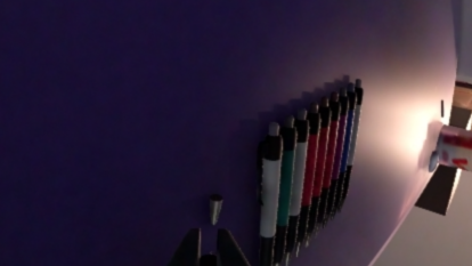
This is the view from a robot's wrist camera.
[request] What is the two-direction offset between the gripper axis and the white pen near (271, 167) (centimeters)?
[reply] 3.8 to the right / 4.6 down
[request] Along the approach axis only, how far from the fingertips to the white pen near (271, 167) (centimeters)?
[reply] 11.2
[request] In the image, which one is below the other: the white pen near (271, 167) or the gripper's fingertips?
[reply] the gripper's fingertips
